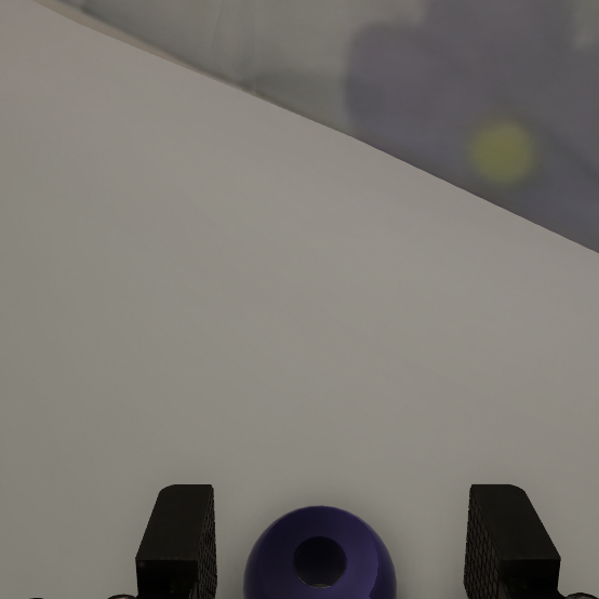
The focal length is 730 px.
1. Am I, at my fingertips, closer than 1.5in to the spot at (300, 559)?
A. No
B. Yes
B
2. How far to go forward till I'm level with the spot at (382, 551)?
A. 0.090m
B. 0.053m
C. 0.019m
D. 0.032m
C
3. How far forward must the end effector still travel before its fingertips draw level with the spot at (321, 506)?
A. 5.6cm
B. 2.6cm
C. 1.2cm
B
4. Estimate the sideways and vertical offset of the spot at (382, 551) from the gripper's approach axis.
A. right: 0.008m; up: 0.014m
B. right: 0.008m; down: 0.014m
B
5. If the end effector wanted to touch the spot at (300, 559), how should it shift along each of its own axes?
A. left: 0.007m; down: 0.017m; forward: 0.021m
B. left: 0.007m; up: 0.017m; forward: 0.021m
A
